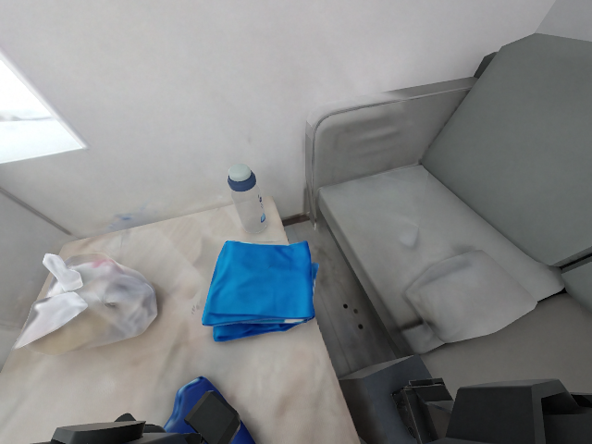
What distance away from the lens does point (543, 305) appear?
0.608 m

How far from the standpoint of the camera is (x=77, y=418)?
1.285 ft

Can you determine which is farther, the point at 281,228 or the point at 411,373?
the point at 281,228

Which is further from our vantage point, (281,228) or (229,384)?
(281,228)

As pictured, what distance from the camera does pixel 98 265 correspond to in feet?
1.545

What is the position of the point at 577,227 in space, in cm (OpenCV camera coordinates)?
(78.8, 1.4, 55.9)

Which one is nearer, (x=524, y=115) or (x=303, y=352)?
(x=303, y=352)

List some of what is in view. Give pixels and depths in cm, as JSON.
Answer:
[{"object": "white plastic bag", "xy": [92, 305], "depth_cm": 41.9}, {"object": "clear water bottle", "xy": [253, 216], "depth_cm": 59.4}, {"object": "grey cushion", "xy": [485, 299], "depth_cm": 53.8}]

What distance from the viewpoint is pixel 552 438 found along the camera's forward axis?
0.309ft

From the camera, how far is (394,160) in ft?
3.105

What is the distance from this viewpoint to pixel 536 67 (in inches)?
23.52

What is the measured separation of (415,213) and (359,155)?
0.328 metres

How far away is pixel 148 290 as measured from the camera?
477mm

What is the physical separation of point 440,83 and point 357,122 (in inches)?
16.27

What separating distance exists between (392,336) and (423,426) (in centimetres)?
37.4

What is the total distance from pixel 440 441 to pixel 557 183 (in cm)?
87.9

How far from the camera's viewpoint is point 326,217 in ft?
2.924

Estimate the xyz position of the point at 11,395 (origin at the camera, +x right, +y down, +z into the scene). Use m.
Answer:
(-0.592, 0.361, 0.416)
